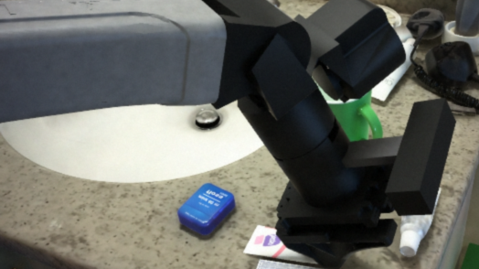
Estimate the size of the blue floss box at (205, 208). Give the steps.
Real span ≈ 5.3 cm
Edges: (188, 226), (224, 190)
Apparent span = √((224 − 188)² + (226 − 190)²) = 51 px
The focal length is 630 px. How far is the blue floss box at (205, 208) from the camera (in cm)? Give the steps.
Distance from the camera = focal length × real span / apparent span = 630 × 5.3 / 51 = 65.5 cm
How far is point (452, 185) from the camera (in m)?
0.662
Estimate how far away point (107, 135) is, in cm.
96.1
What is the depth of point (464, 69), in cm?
76.8
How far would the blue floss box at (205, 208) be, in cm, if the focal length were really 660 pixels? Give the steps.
Distance from the camera = focal length × real span / apparent span = 660 × 5.3 / 51 = 68.6 cm
